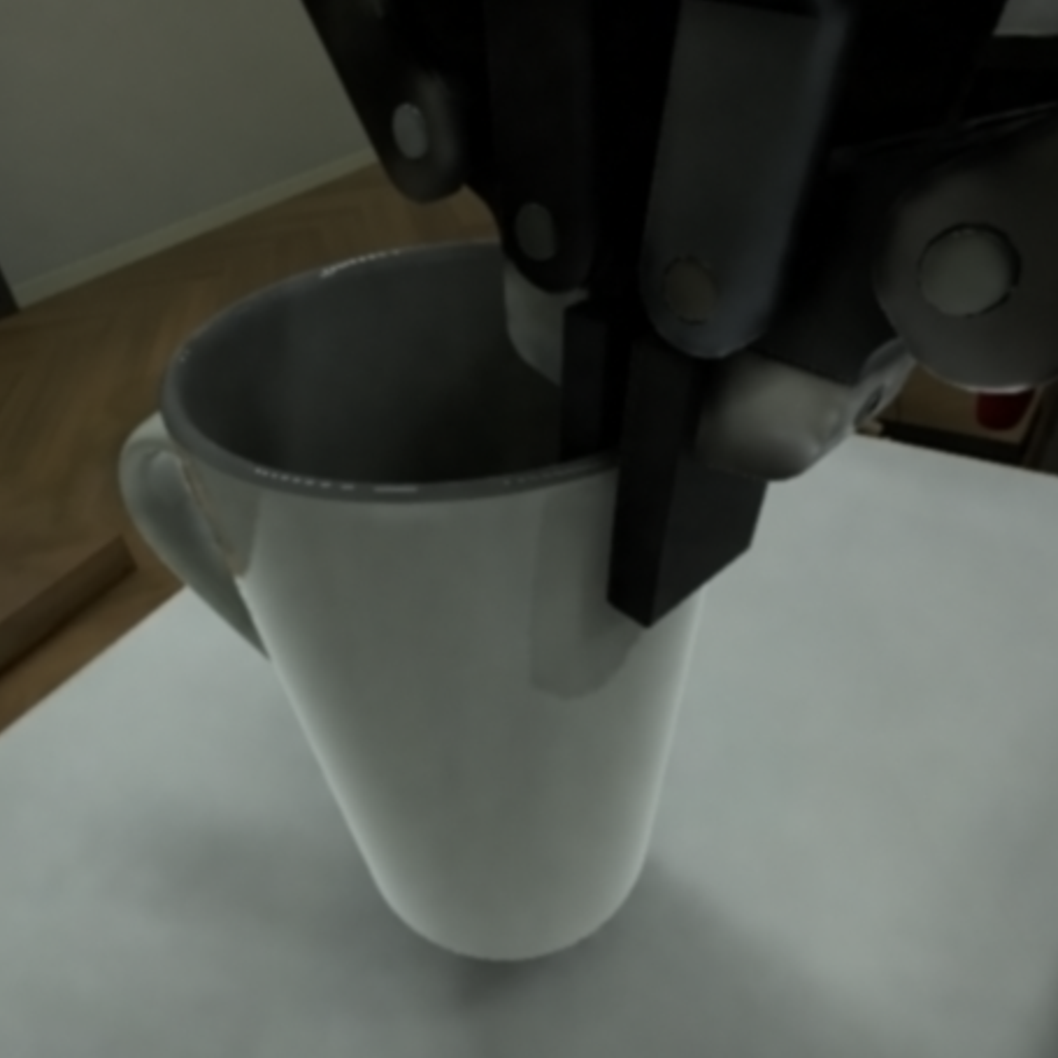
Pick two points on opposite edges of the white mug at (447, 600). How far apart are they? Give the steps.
Physical size ≈ 13.7 cm
Edge pixels: (260, 289), (626, 897)
Size in pixels = √((626 - 260)² + (897 - 289)²) = 710 px
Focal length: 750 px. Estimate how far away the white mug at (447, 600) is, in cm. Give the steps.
Depth = focal length × physical size / size in pixels = 750 × 13.7 / 710 = 14.5 cm
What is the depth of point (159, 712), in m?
0.264
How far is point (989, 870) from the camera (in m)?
0.201
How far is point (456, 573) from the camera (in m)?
0.084
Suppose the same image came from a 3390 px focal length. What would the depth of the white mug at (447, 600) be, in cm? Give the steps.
Depth = focal length × physical size / size in pixels = 3390 × 13.7 / 710 = 65.4 cm
